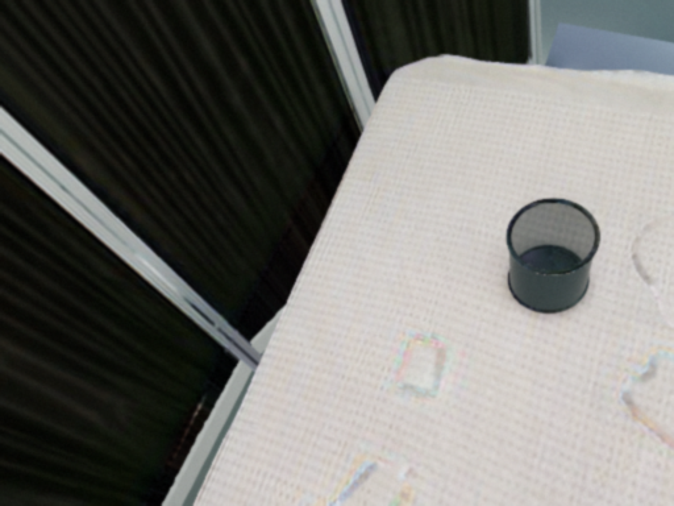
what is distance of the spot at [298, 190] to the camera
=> Approximately 127.4 cm.
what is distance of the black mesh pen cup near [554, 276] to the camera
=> Approximately 58.7 cm.
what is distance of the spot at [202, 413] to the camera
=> Approximately 133.9 cm.
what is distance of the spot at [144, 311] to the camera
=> Approximately 111.0 cm.
